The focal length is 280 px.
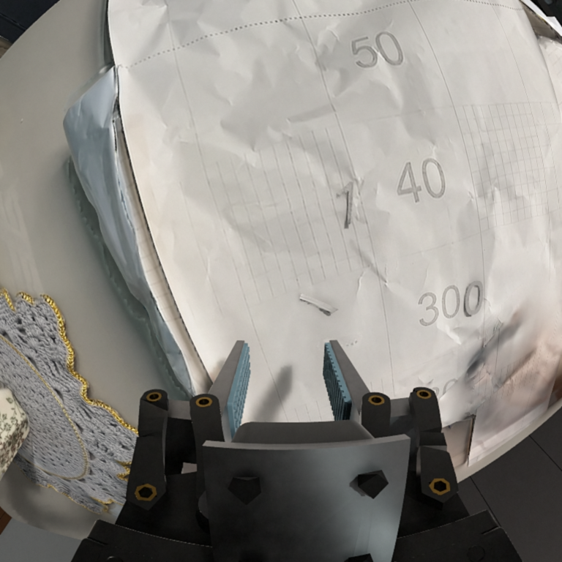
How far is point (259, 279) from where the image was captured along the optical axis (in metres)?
0.193

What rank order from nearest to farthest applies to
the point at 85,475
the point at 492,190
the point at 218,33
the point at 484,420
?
the point at 218,33, the point at 492,190, the point at 484,420, the point at 85,475

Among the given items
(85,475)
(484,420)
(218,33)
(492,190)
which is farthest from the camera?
(85,475)

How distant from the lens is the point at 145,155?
160mm

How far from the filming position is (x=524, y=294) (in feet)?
0.675

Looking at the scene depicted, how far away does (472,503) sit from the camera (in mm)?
899

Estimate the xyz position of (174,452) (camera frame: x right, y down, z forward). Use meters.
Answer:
(-0.043, 0.069, 0.093)

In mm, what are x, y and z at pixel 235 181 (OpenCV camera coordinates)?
(-30, -67, 178)

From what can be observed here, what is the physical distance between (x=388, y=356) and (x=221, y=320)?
13.8 cm

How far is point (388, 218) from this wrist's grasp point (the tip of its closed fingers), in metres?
0.121

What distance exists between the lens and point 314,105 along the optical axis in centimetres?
16.9

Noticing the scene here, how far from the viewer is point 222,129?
0.553ft

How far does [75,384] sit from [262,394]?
20.3 centimetres

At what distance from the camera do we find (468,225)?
0.621 ft

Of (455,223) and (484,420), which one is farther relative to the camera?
(484,420)

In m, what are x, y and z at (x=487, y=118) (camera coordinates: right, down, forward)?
(0.174, -0.136, 0.164)

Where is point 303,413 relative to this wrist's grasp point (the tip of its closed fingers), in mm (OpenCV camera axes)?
(16, 68, 62)

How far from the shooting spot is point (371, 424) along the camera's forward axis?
80mm

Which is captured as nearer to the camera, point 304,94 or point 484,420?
point 304,94

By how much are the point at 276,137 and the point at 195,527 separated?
20.3cm

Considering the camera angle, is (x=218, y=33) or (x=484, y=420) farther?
(x=484, y=420)

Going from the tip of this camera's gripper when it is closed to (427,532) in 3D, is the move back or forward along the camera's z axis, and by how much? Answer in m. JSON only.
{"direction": "back", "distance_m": 0.126}

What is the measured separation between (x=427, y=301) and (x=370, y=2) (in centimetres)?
25.6

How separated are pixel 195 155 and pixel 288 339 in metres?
0.147

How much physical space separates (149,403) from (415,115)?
0.239 metres

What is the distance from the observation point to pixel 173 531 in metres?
0.044

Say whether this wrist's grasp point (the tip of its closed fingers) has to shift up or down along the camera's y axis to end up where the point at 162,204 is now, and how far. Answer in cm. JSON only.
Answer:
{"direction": "up", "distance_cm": 9.7}
